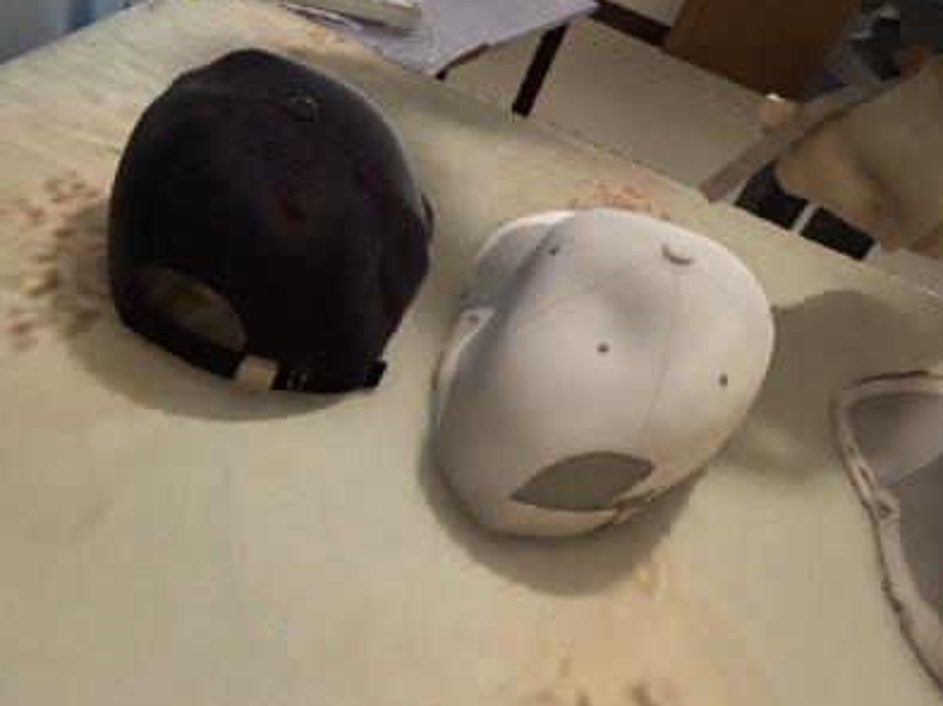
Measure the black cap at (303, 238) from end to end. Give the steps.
True size ~ 16.1 cm
Opposite edges: (120, 158), (418, 289)
Size in pixels = sqrt((418 - 120)**2 + (289 - 158)**2) = 326 px
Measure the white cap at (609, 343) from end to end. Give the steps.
True size ~ 15.8 cm
Opposite edges: (540, 535), (654, 220)
Size in pixels = sqrt((654 - 540)**2 + (535 - 220)**2) = 335 px
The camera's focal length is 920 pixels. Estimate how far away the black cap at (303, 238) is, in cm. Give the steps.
Depth = focal length * true size / size in pixels = 920 * 16.1 / 326 = 45.4 cm
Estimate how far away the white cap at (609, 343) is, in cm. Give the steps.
Depth = focal length * true size / size in pixels = 920 * 15.8 / 335 = 43.4 cm
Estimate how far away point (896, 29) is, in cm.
56.4
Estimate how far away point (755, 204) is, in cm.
111.2
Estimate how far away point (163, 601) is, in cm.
33.9
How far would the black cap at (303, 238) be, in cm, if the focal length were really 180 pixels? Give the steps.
Depth = focal length * true size / size in pixels = 180 * 16.1 / 326 = 8.9 cm
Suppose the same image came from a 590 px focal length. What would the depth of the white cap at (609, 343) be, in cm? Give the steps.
Depth = focal length * true size / size in pixels = 590 * 15.8 / 335 = 27.8 cm
